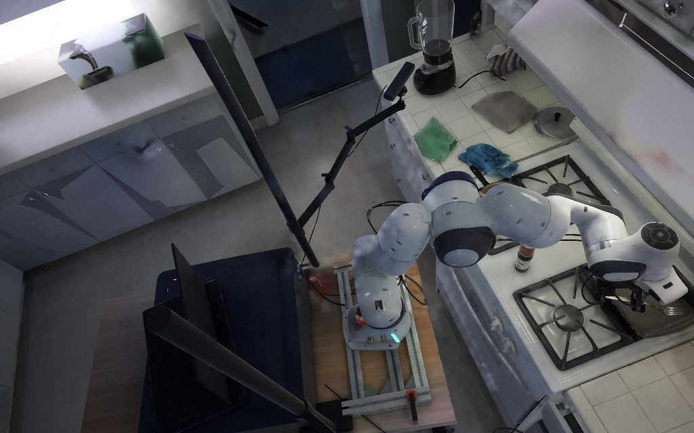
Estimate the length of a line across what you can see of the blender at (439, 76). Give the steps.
Actual span: about 18.3 cm
Edges: (412, 78), (456, 75)
Span in pixels = sqrt((456 - 412)^2 + (78 - 75)^2) = 44 px
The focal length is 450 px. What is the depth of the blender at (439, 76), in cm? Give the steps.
Distance = focal length * actual span / span in pixels = 450 * 18.3 / 44 = 187.2 cm
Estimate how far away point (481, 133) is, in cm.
178.5
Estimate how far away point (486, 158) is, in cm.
166.7
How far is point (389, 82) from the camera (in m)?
2.050
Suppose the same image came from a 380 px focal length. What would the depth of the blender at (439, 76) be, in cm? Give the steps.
Distance = focal length * actual span / span in pixels = 380 * 18.3 / 44 = 158.0 cm
